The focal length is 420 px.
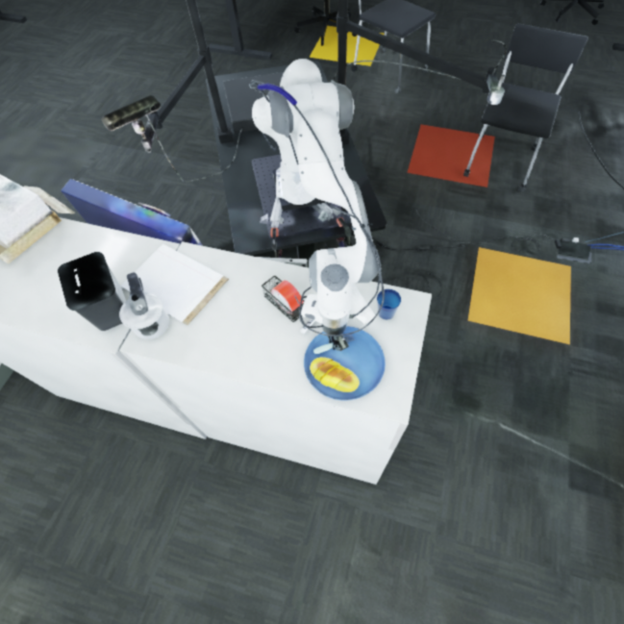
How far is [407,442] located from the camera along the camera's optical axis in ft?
7.070

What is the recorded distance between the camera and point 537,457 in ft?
6.820

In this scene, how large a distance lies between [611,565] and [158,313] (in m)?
2.238

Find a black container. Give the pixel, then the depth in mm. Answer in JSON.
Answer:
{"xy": [86, 275], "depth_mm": 1290}

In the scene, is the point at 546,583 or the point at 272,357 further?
the point at 546,583

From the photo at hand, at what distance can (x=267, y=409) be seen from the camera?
1429 millimetres

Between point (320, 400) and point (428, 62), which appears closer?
point (320, 400)

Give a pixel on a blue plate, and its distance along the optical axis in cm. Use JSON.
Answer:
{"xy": [373, 363], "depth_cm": 126.0}

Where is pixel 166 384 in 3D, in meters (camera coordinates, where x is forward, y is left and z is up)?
(1.522, 0.525, -0.263)

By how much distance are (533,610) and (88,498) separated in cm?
215.5

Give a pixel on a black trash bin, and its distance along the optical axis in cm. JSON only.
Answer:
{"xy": [97, 312], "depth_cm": 128.8}

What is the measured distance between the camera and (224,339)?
133.4 centimetres

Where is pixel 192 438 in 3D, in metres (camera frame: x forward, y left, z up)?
(2.230, 0.636, -0.682)

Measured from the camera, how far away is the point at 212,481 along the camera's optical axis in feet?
6.922

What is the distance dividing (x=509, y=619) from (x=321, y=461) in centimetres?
105.6

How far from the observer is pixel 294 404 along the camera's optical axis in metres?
1.296

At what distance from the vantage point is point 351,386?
3.937 ft

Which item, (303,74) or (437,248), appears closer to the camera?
(303,74)

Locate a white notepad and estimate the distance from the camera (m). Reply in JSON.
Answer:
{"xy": [171, 279], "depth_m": 1.463}

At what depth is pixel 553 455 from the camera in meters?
2.079

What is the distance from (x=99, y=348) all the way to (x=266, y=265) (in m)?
0.601
